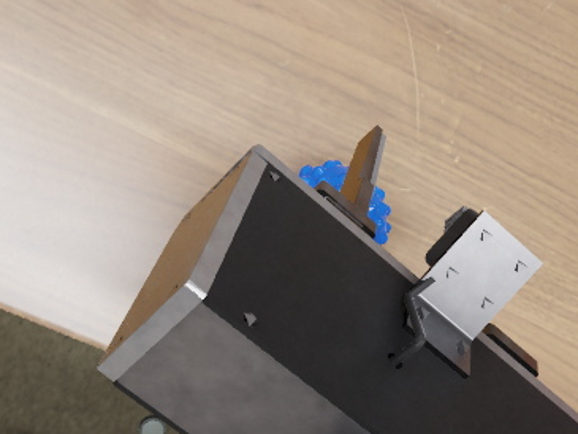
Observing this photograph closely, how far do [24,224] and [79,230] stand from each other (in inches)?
1.06

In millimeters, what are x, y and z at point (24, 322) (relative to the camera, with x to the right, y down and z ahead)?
(-379, 151, 1283)

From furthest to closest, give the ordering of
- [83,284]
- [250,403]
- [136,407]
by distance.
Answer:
1. [136,407]
2. [83,284]
3. [250,403]

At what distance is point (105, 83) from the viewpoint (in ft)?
1.486

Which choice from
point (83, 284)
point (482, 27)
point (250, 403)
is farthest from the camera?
point (482, 27)

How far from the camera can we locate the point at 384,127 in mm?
494

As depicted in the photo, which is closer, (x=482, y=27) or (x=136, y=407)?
(x=482, y=27)

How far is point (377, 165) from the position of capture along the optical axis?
1.188 feet

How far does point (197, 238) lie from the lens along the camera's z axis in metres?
0.245

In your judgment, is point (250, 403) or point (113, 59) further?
point (113, 59)

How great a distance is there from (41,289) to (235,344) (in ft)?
0.826

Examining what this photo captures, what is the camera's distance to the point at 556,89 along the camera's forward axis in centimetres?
52.2

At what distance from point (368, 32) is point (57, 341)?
93.5cm

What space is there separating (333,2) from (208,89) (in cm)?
8.6

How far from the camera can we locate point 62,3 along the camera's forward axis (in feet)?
1.465

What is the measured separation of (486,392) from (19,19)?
0.298 meters

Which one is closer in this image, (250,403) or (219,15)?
(250,403)

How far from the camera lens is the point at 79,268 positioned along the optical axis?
0.452 metres

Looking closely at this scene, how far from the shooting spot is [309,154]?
18.99 inches

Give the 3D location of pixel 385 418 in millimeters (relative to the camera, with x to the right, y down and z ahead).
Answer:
(26, 53, 233)

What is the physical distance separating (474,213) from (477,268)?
0.019 metres

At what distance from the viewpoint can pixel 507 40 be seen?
513 mm

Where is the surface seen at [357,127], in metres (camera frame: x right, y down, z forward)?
(0.038, -0.050, 0.489)
